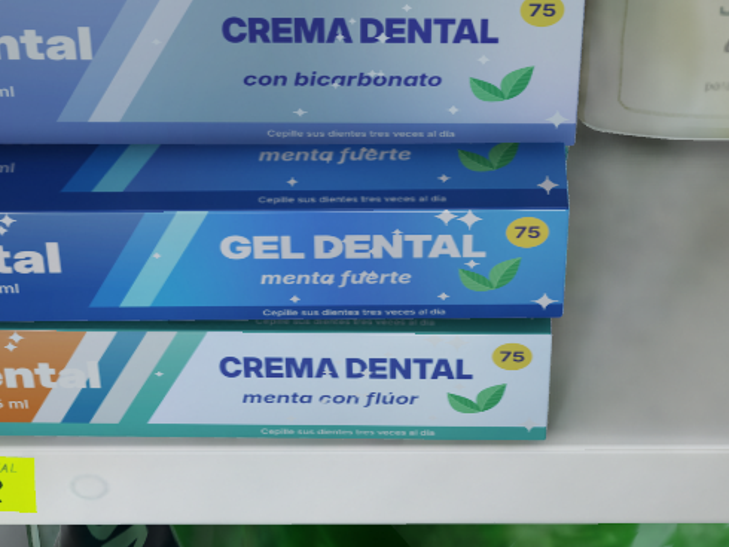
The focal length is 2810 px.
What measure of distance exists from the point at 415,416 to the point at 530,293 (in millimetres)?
40

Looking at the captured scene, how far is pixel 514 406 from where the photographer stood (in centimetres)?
56.1

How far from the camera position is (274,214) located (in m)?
0.53

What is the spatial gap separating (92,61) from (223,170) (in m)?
0.03

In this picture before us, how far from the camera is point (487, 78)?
1.724 feet

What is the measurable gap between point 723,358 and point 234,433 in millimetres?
104

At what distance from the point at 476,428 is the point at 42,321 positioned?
90mm

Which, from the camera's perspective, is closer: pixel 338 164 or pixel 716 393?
pixel 338 164

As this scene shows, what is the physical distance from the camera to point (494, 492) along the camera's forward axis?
577mm

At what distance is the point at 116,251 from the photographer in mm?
533

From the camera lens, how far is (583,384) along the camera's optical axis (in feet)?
1.90

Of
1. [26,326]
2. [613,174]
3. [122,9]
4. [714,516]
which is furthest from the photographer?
[613,174]

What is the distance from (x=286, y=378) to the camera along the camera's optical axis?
0.56 meters

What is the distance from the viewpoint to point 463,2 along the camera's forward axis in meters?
0.51

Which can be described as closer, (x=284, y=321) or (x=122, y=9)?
(x=122, y=9)

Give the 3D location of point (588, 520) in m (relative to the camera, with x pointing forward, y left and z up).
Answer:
(0.584, -0.047, -0.052)

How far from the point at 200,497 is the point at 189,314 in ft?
0.17

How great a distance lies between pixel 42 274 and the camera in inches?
21.16

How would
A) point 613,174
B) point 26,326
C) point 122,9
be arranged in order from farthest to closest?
point 613,174 > point 26,326 > point 122,9

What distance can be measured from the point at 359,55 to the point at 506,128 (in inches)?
1.32

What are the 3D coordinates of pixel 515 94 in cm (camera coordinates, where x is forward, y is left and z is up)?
(52.8, -2.8, 3.4)

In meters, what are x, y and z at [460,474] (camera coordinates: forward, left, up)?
(0.573, -0.020, -0.041)

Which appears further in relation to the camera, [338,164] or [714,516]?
[714,516]
